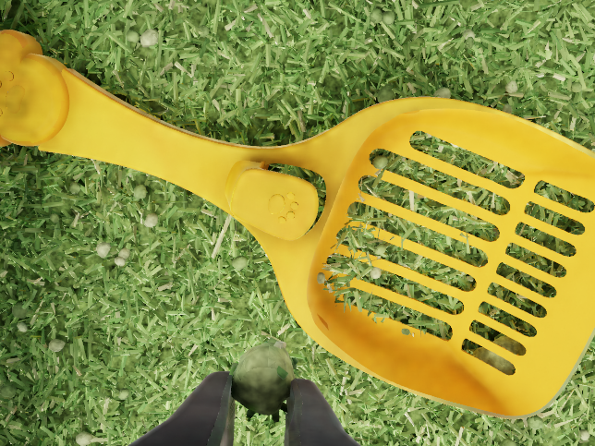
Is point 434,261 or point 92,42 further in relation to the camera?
point 434,261

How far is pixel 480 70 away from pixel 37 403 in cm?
21.7

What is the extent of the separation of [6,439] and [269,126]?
166 mm

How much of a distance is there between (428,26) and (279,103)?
0.061 metres

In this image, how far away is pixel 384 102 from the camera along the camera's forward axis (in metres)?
0.210

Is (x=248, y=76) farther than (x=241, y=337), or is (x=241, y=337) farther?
(x=241, y=337)

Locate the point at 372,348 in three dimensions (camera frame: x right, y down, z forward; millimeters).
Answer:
(29, 48, 248)

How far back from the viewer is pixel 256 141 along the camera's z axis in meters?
0.241

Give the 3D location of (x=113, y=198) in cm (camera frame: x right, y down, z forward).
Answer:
(-6.9, -0.9, 23.9)

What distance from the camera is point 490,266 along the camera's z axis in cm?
24.8

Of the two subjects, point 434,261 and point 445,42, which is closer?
point 445,42

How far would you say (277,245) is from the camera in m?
0.220

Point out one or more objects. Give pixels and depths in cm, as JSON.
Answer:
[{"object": "yellow-orange litter scoop", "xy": [74, 113], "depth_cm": 21.7}]

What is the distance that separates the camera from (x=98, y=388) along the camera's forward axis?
258mm

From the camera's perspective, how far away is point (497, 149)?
240 millimetres

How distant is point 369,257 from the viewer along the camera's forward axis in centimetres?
25.1

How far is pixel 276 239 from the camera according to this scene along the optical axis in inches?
8.64

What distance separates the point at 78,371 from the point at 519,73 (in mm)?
206
